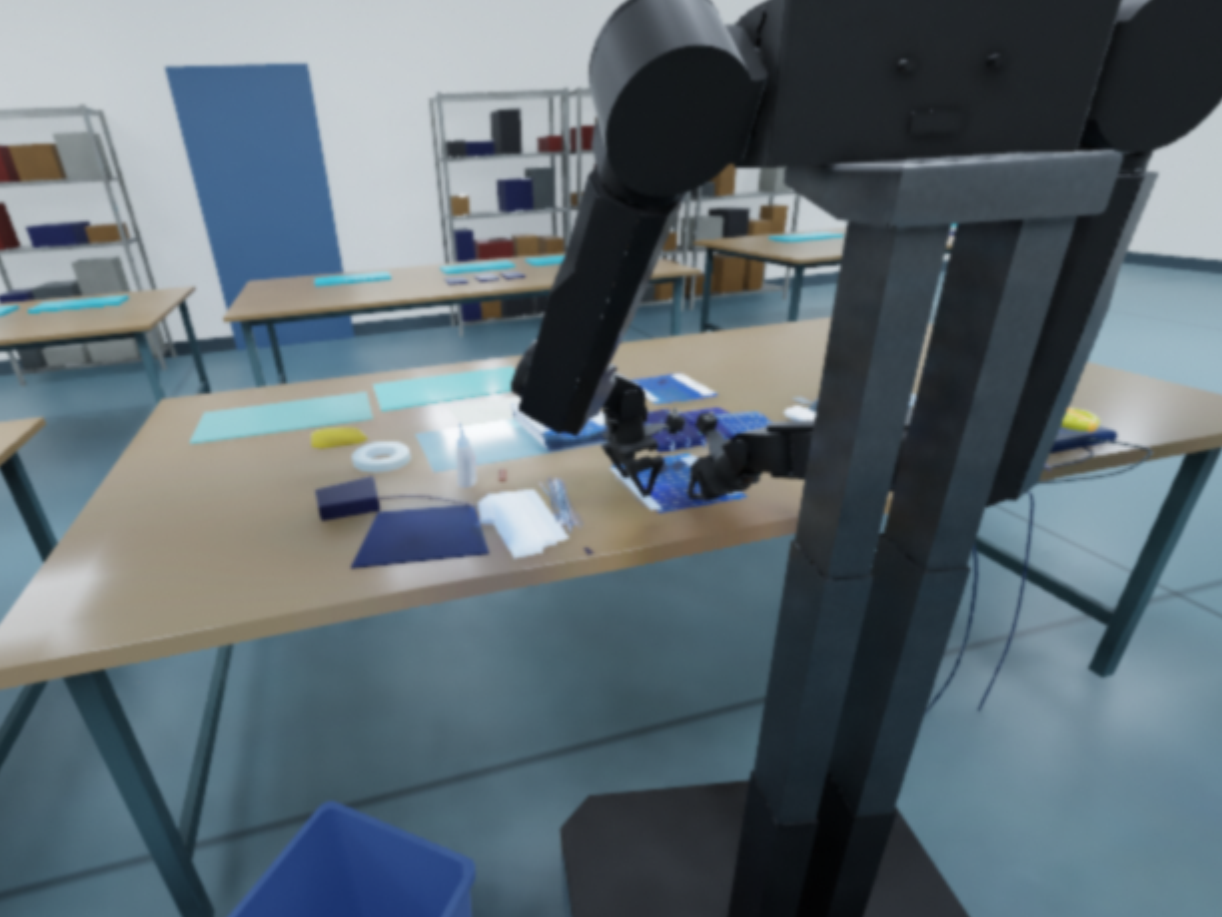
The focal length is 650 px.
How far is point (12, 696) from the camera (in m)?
1.911
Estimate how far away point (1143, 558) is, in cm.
160.4
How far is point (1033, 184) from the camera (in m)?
0.454
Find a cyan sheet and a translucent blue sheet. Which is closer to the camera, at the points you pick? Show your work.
Cyan sheet: at (270, 422), depth: about 164.0 cm
Translucent blue sheet: at (490, 440), depth: about 146.4 cm
Depths: 146.4 < 164.0
Closer to the camera: translucent blue sheet
